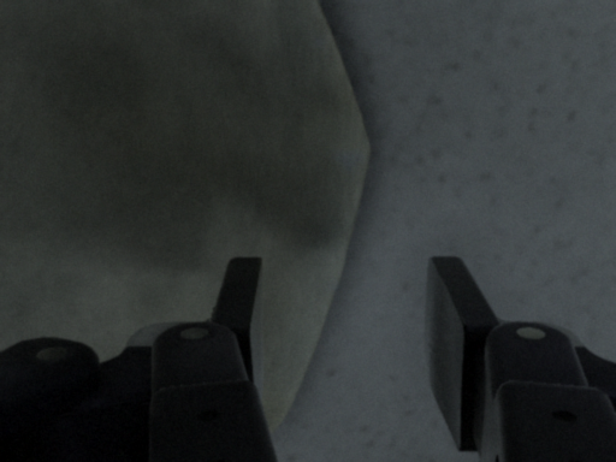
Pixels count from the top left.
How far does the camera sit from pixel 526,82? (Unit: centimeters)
17.0 cm.
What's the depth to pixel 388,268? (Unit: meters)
0.184 m.
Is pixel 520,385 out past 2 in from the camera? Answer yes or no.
Yes.
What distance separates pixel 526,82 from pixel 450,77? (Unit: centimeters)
They're about 1.8 cm apart.
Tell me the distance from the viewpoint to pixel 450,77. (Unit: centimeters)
Somewhere near 17.0 cm.
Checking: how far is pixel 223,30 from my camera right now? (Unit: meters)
Approximately 0.150 m.
